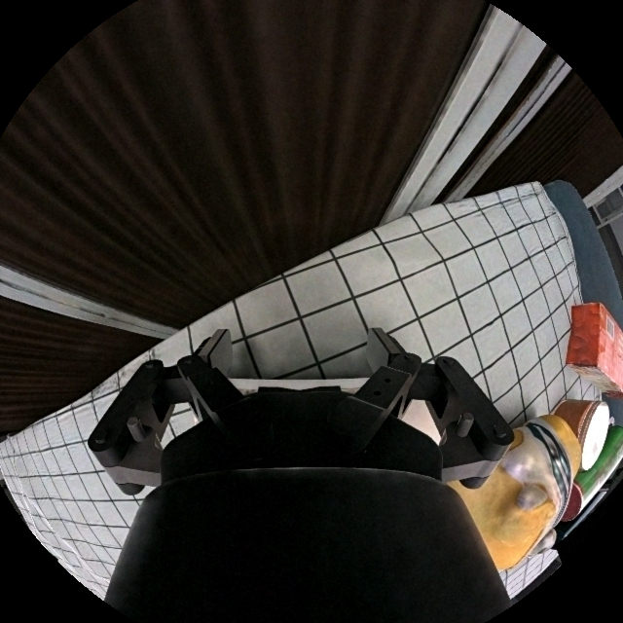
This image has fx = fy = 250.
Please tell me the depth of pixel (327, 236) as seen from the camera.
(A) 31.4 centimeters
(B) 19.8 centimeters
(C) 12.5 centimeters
A
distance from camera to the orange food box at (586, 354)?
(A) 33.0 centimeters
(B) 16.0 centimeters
B
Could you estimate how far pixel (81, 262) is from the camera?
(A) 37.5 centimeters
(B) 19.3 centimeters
B
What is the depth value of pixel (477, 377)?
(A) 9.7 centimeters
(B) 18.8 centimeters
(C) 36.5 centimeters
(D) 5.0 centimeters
B
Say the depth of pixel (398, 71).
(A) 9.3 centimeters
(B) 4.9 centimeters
A
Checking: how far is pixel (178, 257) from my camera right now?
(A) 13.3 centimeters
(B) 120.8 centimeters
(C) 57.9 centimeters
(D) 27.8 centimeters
D
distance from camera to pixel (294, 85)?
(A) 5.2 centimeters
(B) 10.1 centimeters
B
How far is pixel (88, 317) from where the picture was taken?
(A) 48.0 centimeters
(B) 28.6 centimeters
B
